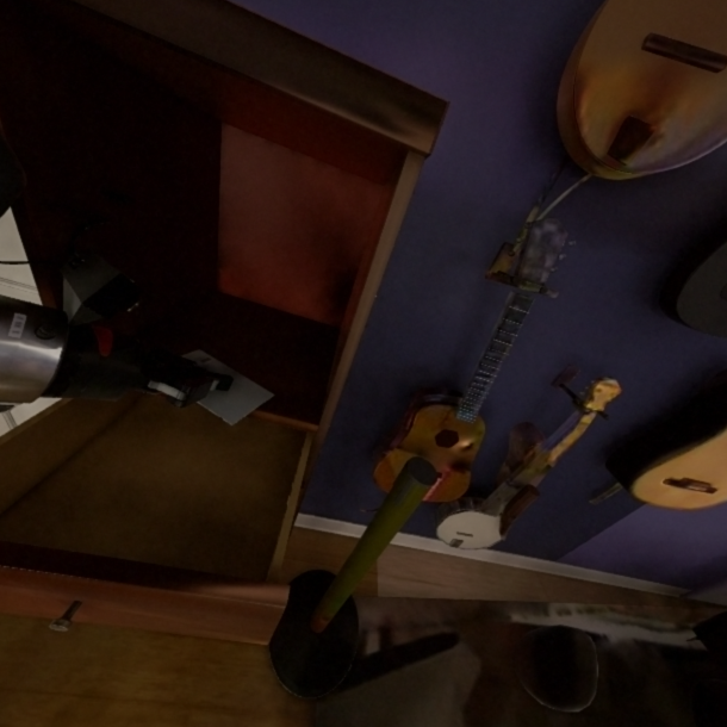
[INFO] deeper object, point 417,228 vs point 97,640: point 97,640
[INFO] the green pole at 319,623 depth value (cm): 90.8
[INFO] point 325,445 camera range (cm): 99.8
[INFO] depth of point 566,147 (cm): 47.6
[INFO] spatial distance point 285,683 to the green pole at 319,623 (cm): 18.6
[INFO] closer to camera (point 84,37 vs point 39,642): point 84,37
